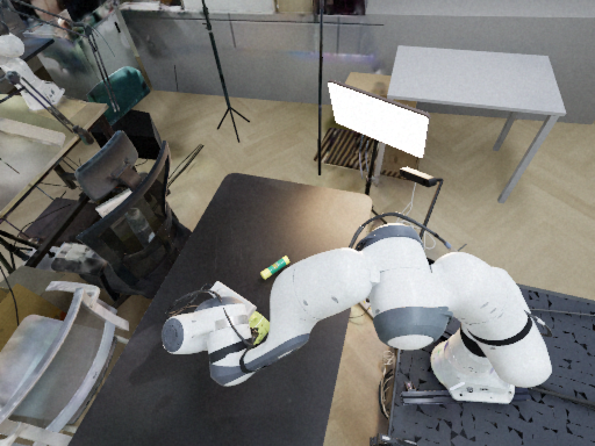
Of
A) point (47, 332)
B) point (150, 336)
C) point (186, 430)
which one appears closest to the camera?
point (186, 430)

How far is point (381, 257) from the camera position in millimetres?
567

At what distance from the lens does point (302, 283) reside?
55.9 centimetres

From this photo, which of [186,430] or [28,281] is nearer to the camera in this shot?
[186,430]

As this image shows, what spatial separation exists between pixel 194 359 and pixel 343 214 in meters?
0.780

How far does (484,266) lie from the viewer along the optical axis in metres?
0.546

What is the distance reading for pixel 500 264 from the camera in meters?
2.053

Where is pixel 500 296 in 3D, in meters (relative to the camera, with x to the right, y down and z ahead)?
(0.334, 0.122, 0.558)

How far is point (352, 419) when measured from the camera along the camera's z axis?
159.5 centimetres

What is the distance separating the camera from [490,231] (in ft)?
7.224

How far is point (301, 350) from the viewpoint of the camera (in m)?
1.085

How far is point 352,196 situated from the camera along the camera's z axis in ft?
4.840

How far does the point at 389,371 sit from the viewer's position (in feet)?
5.473

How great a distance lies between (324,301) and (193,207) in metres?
2.101

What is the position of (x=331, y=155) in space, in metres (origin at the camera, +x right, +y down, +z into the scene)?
(0.276, -0.548, 2.731)

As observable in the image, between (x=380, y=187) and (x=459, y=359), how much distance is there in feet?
5.779

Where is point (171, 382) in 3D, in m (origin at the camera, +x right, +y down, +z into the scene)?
(-0.390, 0.494, 1.047)

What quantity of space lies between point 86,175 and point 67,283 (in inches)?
21.96

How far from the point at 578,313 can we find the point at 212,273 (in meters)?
1.250

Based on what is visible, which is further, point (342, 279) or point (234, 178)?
point (234, 178)

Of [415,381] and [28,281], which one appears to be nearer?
[415,381]

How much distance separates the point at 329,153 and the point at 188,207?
3.850 ft

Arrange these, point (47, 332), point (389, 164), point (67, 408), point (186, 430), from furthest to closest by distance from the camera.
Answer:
point (389, 164), point (47, 332), point (67, 408), point (186, 430)
